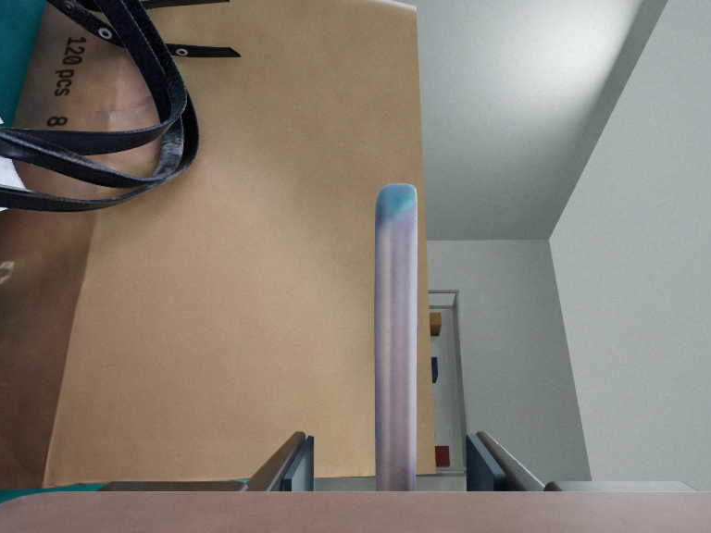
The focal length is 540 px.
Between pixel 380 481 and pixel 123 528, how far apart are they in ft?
0.298

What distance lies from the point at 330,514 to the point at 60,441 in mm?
360

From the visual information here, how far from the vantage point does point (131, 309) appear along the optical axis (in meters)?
0.410

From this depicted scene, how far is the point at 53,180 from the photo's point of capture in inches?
17.55

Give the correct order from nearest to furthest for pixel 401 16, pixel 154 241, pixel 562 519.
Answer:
pixel 562 519 → pixel 154 241 → pixel 401 16

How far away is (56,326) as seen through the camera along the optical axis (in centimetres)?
39.7

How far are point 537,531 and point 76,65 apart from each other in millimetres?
543

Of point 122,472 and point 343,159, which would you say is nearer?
point 122,472

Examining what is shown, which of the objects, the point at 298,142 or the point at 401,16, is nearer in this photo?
the point at 298,142

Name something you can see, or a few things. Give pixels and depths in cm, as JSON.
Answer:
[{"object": "phone", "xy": [396, 437], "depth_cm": 14.8}]

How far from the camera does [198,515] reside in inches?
2.87

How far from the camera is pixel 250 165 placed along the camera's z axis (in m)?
0.489

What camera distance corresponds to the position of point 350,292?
1.524 feet

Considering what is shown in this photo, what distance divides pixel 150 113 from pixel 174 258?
0.139 m

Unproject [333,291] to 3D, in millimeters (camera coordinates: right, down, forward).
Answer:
(-18, 22, 460)

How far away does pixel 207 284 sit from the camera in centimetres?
43.4

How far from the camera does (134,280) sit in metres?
0.419

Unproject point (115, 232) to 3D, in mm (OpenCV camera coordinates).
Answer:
(-187, -26, 427)
